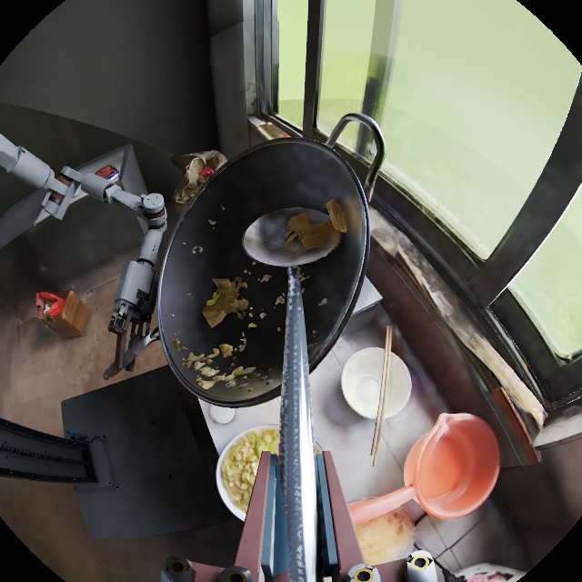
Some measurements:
Operator: How far apart are the fingertips and the batten located at (501, 371)?
Robot: Close to 405 millimetres.
